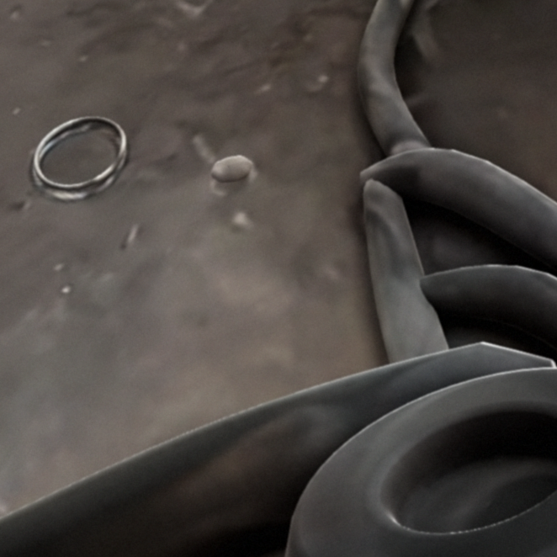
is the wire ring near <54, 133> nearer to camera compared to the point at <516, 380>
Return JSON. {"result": false}
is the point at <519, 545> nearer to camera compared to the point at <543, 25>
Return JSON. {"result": true}
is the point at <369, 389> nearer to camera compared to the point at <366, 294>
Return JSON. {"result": true}
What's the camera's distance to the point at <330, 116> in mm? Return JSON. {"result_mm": 864}
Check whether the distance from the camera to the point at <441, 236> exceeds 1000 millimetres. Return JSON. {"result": false}
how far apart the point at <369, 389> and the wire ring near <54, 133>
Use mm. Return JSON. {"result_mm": 289}
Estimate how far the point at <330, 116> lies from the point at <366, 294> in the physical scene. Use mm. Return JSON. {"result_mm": 99}
